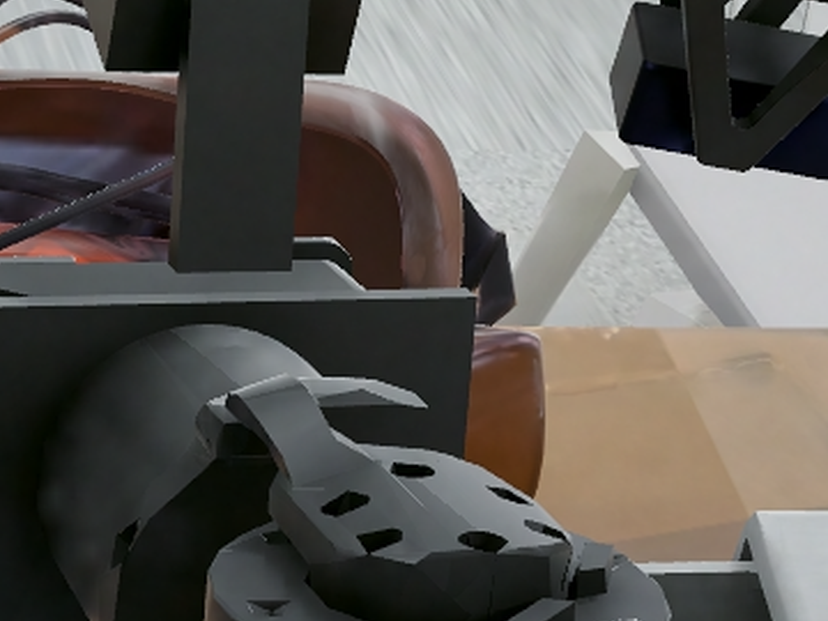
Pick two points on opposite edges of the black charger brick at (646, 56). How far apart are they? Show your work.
Physical span ≈ 4.1 cm
Endpoints: (641, 2), (655, 149)
Span in the image = √((655 - 641)² + (149 - 2)²) = 148 px
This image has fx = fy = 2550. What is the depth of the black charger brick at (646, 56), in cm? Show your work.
Distance from the camera = focal length · physical span / span in the image = 2550 · 4.1 / 148 = 70.6 cm
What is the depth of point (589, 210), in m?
2.25
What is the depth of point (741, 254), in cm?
212.6
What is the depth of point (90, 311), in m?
0.44
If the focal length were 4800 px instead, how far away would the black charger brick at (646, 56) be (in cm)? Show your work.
Distance from the camera = focal length · physical span / span in the image = 4800 · 4.1 / 148 = 133.0 cm
